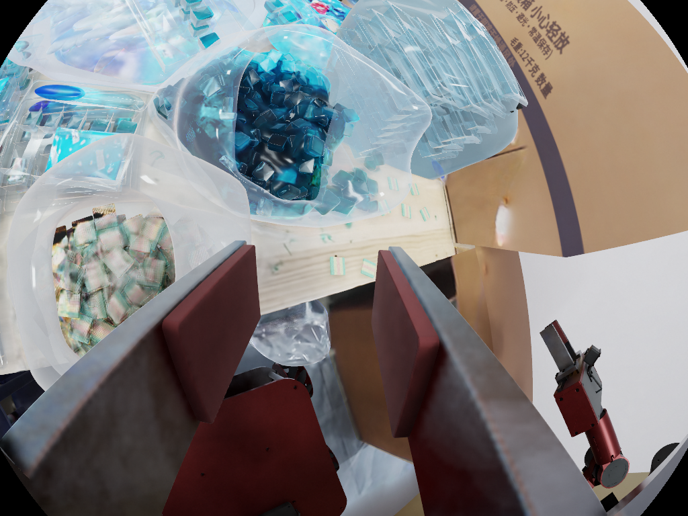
what is the distance from camera to the spot at (534,162) minus the distance to the spot at (562,369)
[cm] Answer: Looks like 12.9 centimetres.
How far back is the spot at (271,490) relative to the spot at (109,284), as seen by the camera in cm? Answer: It's 38.8 centimetres deeper.
Which is nearest the camera out of the spot at (410,338) and the spot at (291,56)? Answer: The spot at (410,338) is closest.
Can you estimate how far the spot at (289,62) is from the spot at (562,369) in cm? Answer: Around 55.6 centimetres, point to point.
What's the spatial distance between the spot at (291,56) and the spot at (109,284) in cm? Answer: Around 32.2 centimetres.
Guess how far the spot at (289,62) is from the lens. [cm] Answer: The depth is 26.8 centimetres.
